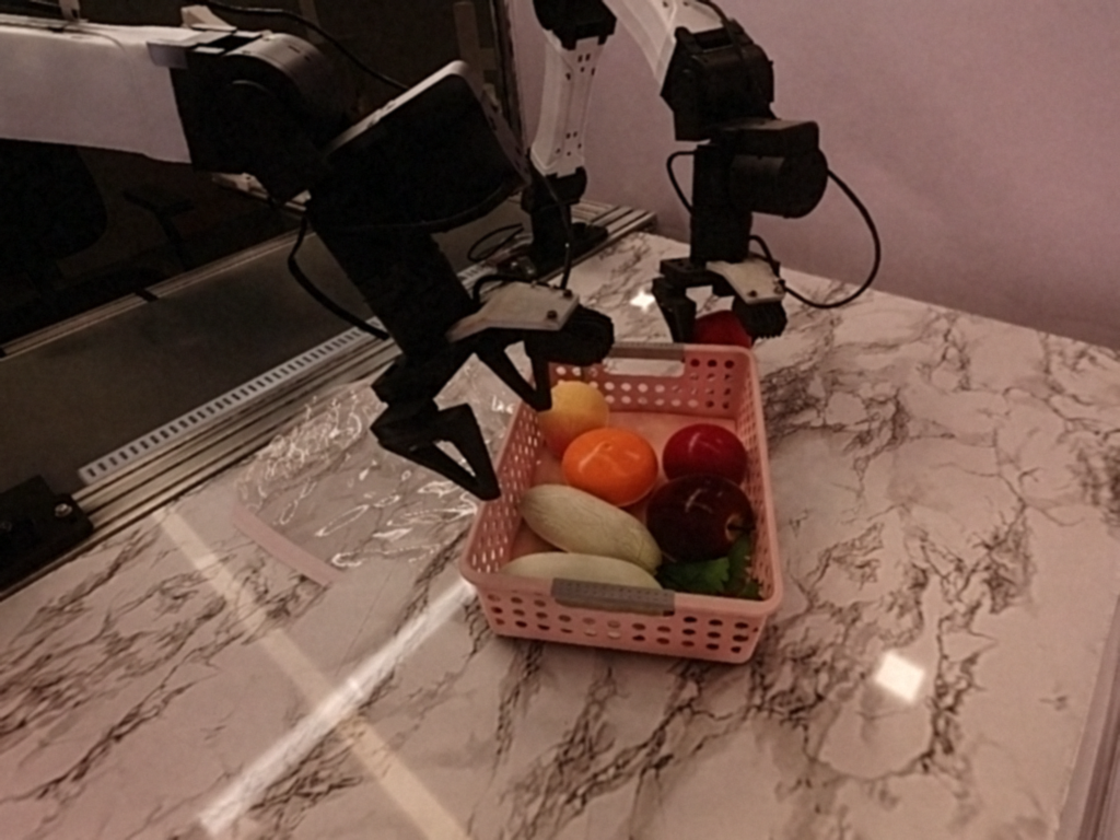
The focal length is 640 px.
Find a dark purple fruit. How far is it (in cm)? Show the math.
Position in the image: (718, 503)
Opposite edges: (692, 474), (706, 560)
Size in the image = sqrt((706 - 692)^2 + (560 - 474)^2) = 87 px
Physical size ≈ 6.7 cm
Depth = focal length * physical size / size in the image = 640 * 6.7 / 87 = 49.3 cm
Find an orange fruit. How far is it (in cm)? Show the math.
Position in the image: (616, 464)
Opposite edges: (568, 445), (655, 483)
Size in the image = sqrt((655 - 568)^2 + (483 - 445)^2) = 95 px
Physical size ≈ 8.2 cm
Depth = focal length * physical size / size in the image = 640 * 8.2 / 95 = 55.2 cm
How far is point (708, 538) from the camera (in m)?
0.460
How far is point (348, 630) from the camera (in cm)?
49.5
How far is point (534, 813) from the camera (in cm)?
38.4
